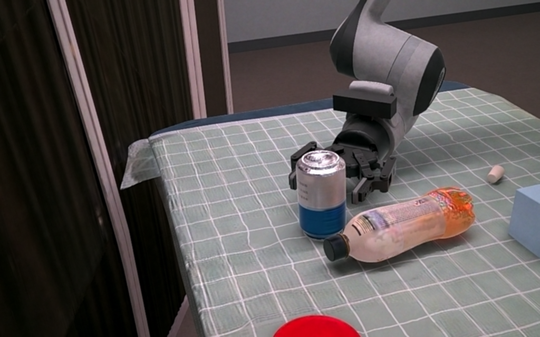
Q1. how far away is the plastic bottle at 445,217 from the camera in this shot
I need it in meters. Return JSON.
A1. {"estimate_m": 0.731}

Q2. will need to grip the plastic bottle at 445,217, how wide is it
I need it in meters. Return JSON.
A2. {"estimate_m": 0.058}

